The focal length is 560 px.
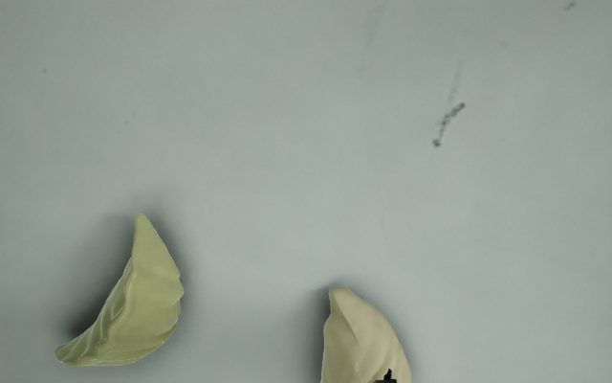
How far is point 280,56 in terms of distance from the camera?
18.1 centimetres

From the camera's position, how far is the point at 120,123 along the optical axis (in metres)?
0.189

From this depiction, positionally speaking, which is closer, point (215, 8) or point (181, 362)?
point (215, 8)

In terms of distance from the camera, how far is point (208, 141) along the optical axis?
187 mm

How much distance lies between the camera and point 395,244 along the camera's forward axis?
18.8 centimetres

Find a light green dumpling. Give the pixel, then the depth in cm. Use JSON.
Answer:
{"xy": [131, 310], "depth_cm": 17.0}

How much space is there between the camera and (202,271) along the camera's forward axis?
0.640 feet

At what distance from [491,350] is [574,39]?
10.6 centimetres

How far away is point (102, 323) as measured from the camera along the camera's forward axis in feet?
0.586

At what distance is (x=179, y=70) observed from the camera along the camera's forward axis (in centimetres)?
18.4

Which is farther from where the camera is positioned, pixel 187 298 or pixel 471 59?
pixel 187 298

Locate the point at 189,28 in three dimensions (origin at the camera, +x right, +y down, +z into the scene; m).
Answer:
(-0.038, -0.053, 0.182)

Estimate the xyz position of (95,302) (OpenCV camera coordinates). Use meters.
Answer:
(-0.076, 0.040, 0.200)

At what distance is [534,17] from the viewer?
17.3 cm

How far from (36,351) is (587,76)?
21.3 cm

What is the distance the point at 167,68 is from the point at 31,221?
0.074 m

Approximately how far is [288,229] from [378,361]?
0.052m
